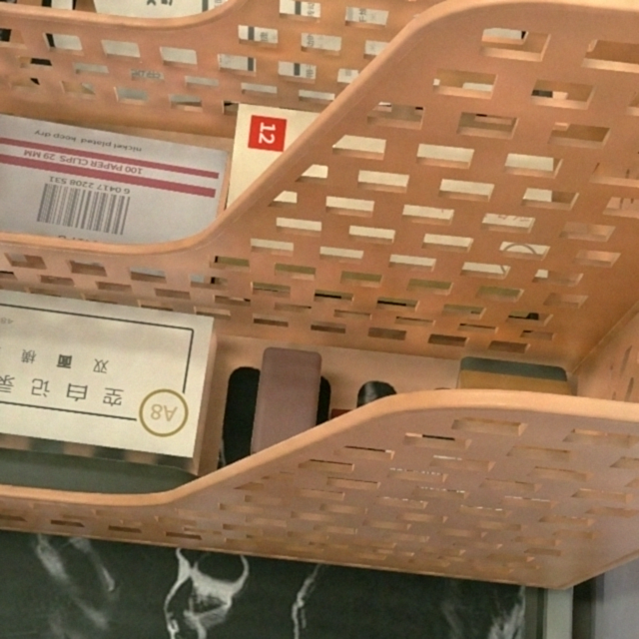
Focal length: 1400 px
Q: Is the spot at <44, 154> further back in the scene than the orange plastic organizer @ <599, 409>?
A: yes
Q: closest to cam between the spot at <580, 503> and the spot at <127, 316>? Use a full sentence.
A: For the spot at <580, 503> versus the spot at <127, 316>, closer to the camera is the spot at <580, 503>.
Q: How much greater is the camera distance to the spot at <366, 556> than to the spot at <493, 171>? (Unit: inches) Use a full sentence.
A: How much farther the spot at <366, 556> is than the spot at <493, 171> from the camera: 5.3 in.
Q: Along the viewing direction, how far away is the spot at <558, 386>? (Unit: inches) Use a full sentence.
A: From the viewpoint of this photo, the spot at <558, 386> is 19.8 in away.
